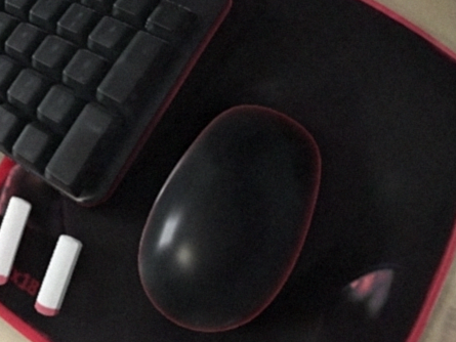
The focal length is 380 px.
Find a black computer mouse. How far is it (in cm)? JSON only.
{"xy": [197, 262], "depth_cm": 12.1}
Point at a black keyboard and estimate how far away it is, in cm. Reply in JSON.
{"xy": [74, 66], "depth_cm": 15.3}
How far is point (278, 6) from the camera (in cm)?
18.8
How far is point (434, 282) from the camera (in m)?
0.149
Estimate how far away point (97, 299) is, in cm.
14.9
